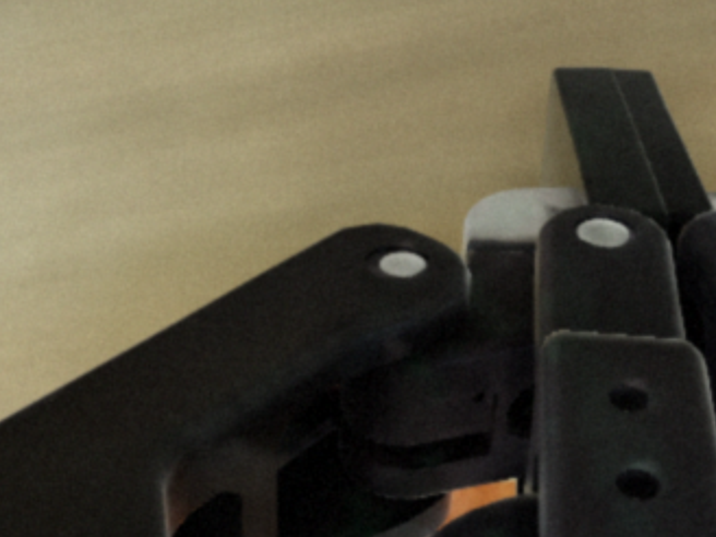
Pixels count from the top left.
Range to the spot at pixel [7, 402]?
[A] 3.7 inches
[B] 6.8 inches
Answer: B
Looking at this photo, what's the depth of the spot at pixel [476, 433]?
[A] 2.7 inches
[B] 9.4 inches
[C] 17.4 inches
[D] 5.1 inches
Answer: D
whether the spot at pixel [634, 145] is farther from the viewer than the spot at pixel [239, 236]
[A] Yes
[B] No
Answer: B
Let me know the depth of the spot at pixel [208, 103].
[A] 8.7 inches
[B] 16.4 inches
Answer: A
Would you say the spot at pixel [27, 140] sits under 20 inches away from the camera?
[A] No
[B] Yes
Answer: B
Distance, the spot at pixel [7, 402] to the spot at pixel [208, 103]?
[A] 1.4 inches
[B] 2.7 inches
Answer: B
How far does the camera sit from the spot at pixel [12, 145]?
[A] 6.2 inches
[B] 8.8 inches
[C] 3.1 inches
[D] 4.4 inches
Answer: B
